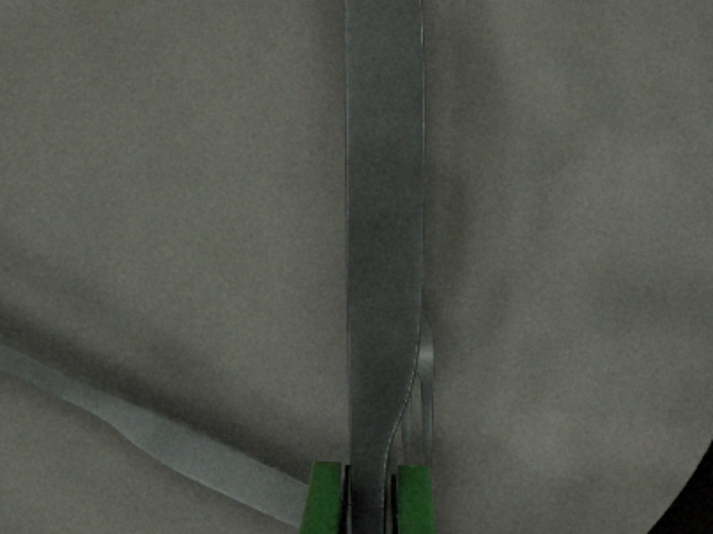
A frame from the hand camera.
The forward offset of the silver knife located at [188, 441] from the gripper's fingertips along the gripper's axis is 2.8 centimeters.
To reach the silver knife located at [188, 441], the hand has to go left.
